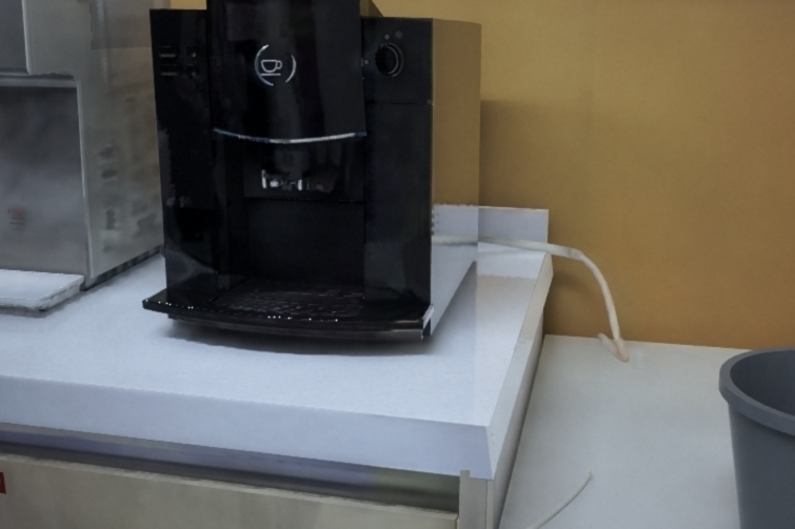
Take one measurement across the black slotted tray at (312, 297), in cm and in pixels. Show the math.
True size: about 13.7 cm
Edges: (230, 290), (359, 301)
Size in the image = sqrt((359 - 230)^2 + (301 - 290)^2) = 129 px
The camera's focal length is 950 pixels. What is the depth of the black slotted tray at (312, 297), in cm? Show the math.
Depth = focal length * true size / size in the image = 950 * 13.7 / 129 = 100.9 cm
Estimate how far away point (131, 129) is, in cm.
117.8
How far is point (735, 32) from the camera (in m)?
1.235
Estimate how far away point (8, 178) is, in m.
1.098
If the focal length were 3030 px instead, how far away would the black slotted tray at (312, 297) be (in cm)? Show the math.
Depth = focal length * true size / size in the image = 3030 * 13.7 / 129 = 321.8 cm
